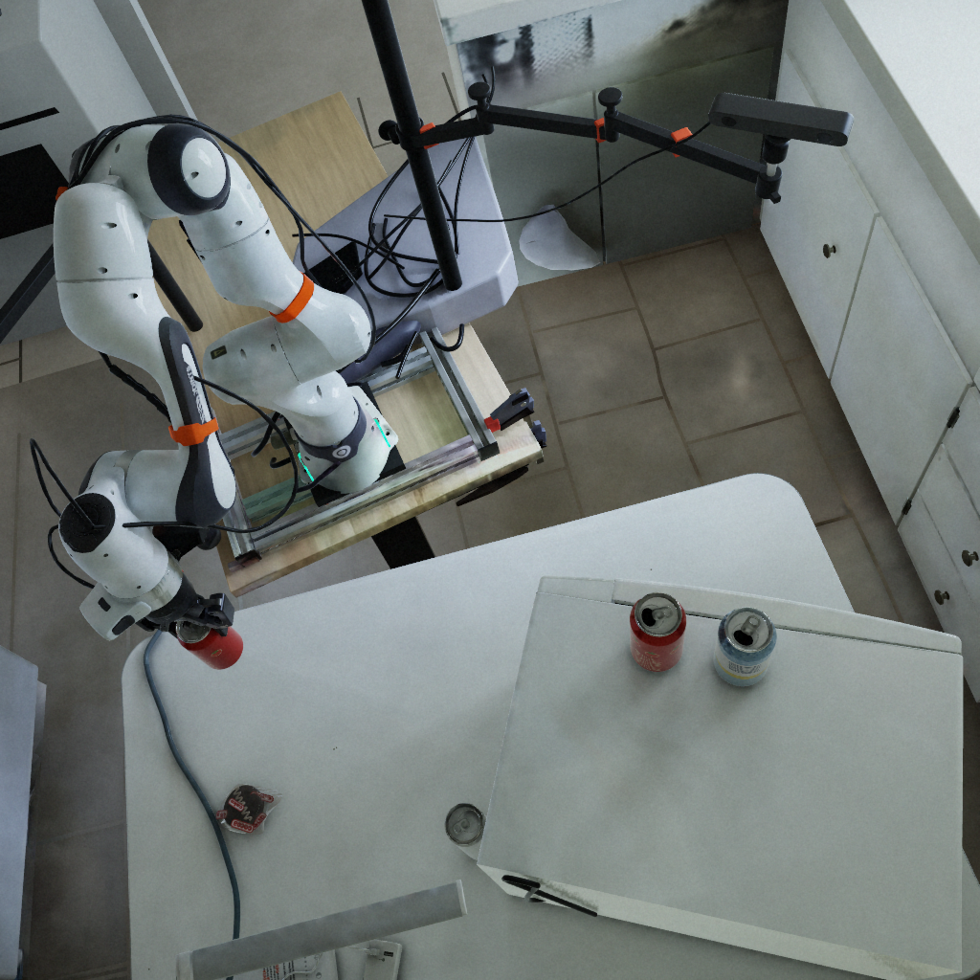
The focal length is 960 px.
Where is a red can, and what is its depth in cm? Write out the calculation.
Pixel: (651, 646)
Endpoints: (629, 632), (684, 632)
Apparent span = 684 - 629 = 55 px
Physical span ≈ 6.4 cm
Distance = focal length · physical span / apparent span = 960 · 6.4 / 55 = 111.7 cm
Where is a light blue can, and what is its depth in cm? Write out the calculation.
Pixel: (747, 633)
Endpoints: (717, 637), (771, 655)
Apparent span = √((771 - 717)² + (655 - 637)²) = 57 px
Physical span ≈ 6.3 cm
Distance = focal length · physical span / apparent span = 960 · 6.3 / 57 = 106.1 cm
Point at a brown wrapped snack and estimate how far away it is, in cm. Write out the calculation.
Pixel: (233, 816)
Endpoints: (226, 796), (266, 817)
Apparent span = √((266 - 226)² + (817 - 796)²) = 45 px
Physical span ≈ 7.1 cm
Distance = focal length · physical span / apparent span = 960 · 7.1 / 45 = 151.5 cm
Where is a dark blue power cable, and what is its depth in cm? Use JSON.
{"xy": [229, 865], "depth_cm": 143.2}
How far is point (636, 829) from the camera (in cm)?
111.0
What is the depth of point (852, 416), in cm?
237.7
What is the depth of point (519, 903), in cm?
137.9
